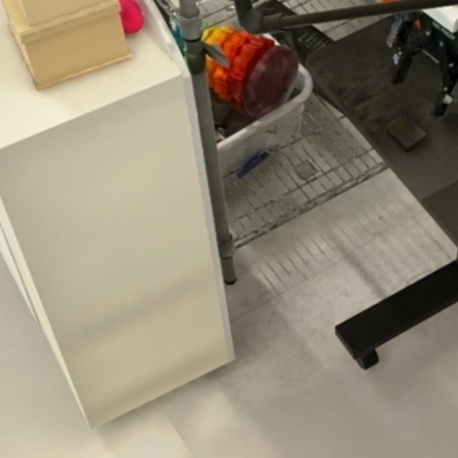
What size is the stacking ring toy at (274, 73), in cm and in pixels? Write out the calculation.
Actual span ≈ 14.6 cm
Edge pixels: (254, 116), (288, 47)
Span in the image = √((288 - 254)² + (116 - 47)²) = 77 px
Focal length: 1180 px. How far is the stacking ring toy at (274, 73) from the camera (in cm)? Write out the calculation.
Distance from the camera = focal length × actual span / span in the image = 1180 × 14.6 / 77 = 223.7 cm
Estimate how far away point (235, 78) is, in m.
2.216
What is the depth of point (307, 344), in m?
2.265
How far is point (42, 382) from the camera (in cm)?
222.5
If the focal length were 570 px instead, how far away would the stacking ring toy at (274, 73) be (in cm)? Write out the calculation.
Distance from the camera = focal length × actual span / span in the image = 570 × 14.6 / 77 = 108.1 cm
